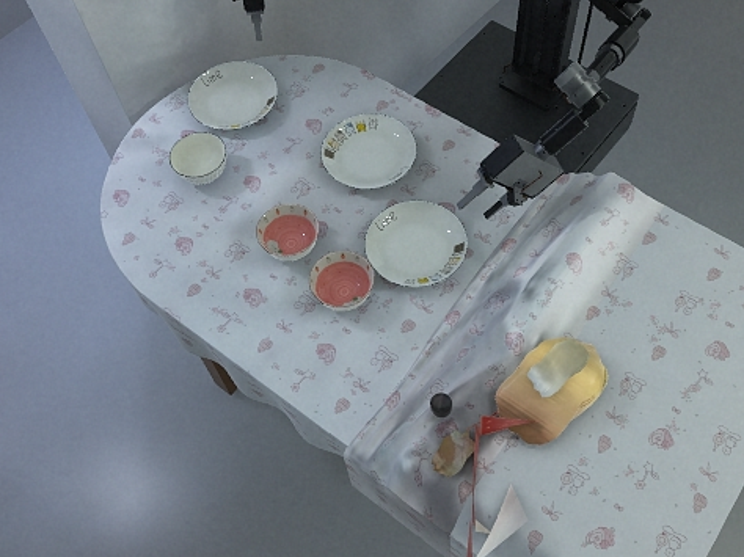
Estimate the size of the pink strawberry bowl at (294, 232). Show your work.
Actual span ≈ 12.4 cm
Opposite edges: (255, 232), (318, 232)
Apparent span = 318 - 255 = 63 px
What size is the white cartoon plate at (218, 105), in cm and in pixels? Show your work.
Actual span ≈ 20.1 cm
Opposite edges: (188, 95), (277, 95)
Apparent span = 277 - 188 = 89 px
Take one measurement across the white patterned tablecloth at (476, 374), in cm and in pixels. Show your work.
Actual span ≈ 76.8 cm
Opposite edges: (392, 516), (595, 176)
Apparent span = sqrt((595 - 392)^2 + (516 - 176)^2) = 396 px
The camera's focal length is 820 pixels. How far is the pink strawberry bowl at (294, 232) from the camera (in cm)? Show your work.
Depth = focal length * actual span / apparent span = 820 * 12.4 / 63 = 161.4 cm
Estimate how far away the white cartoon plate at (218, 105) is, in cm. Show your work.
Depth = focal length * actual span / apparent span = 820 * 20.1 / 89 = 185.2 cm
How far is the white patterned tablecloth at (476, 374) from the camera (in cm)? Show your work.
Depth = focal length * actual span / apparent span = 820 * 76.8 / 396 = 159.0 cm
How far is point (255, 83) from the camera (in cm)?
187.7
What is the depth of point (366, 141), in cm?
178.0
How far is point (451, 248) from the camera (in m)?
1.630
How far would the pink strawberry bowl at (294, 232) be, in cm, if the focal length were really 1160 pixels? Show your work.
Depth = focal length * actual span / apparent span = 1160 * 12.4 / 63 = 228.3 cm
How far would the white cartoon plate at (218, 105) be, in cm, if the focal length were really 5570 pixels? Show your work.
Depth = focal length * actual span / apparent span = 5570 * 20.1 / 89 = 1257.9 cm
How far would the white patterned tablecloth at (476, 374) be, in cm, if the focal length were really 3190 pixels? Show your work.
Depth = focal length * actual span / apparent span = 3190 * 76.8 / 396 = 618.7 cm
